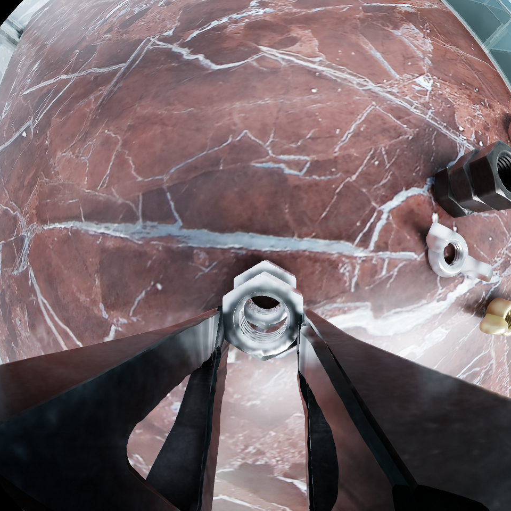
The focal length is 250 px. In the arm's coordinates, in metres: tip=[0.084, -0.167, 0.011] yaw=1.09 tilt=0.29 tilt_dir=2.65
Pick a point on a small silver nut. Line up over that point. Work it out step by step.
Small silver nut: at (436, 239)
Going straight down, the gripper lands at: (268, 319)
Gap right in the image ≈ 0.068 m
Gap up in the image ≈ 0.030 m
Image right, in the arm's axes = (cos(yaw), sin(yaw)) = (cos(1.09), sin(1.09)) = (0.462, 0.887)
Image up, in the arm's axes = (-sin(yaw), cos(yaw)) = (-0.887, 0.462)
Move = gap right × image right + gap up × image up = 0.068 × (0.462, 0.887) + 0.030 × (-0.887, 0.462) = (0.005, 0.074) m
Goal = tip + move = (0.084, -0.167) + (0.005, 0.074) = (0.089, -0.093) m
Distance to move = √(0.005² + 0.074²) = 0.074 m
Lined up before the move (within 0.02 m)? 0.074 ≥ 0.02, so no
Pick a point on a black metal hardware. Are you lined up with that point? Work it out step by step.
Black metal hardware: at (442, 185)
Going straight down, the gripper lands at: (268, 319)
Gap right in the image ≈ 0.077 m
Gap up in the image ≈ 0.055 m
Image right, in the arm's axes = (cos(yaw), sin(yaw)) = (cos(1.09), sin(1.09)) = (0.462, 0.887)
Image up, in the arm's axes = (-sin(yaw), cos(yaw)) = (-0.887, 0.462)
Move = gap right × image right + gap up × image up = 0.077 × (0.462, 0.887) + 0.055 × (-0.887, 0.462) = (-0.013, 0.094) m
Goal = tip + move = (0.084, -0.167) + (-0.013, 0.094) = (0.071, -0.073) m
Distance to move = √((-0.013)² + 0.094²) = 0.095 m
Lined up (within 0.02 m)? 0.095 ≥ 0.02, so no
